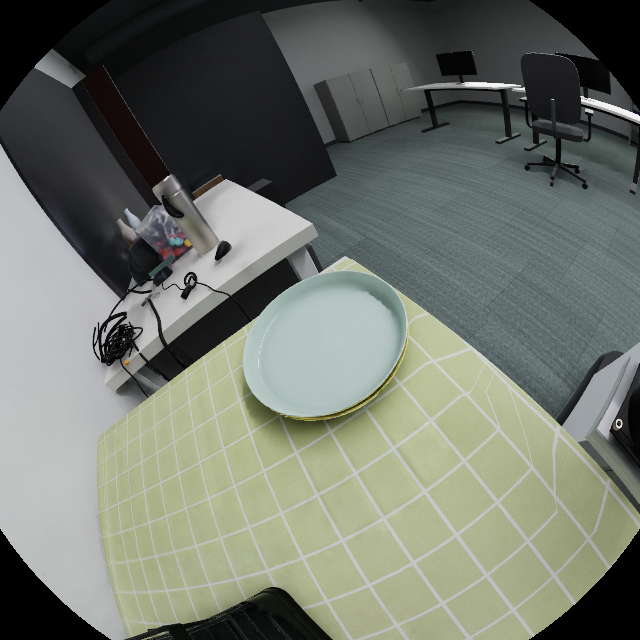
1. Work out how far the pale green plate near (360, 338) is from the camera's viewpoint. [cm]
26.9 cm
2. distance from camera to the steel flask near (170, 195)? [cm]
50.3 cm
3. Which one is closer to the lens, pixel (507, 298) or the black dish rack near (246, 606), in this image?
the black dish rack near (246, 606)
4. Find how much deeper pixel (298, 534) is than pixel (270, 600) in this image. [cm]
5.5 cm
5. What's the distance from my viewpoint to pixel (485, 560)? [cm]
10.8 cm
6. If you stretched a string from pixel (298, 534) straight to the steel flask near (170, 195), how long would it be? [cm]
67.0 cm
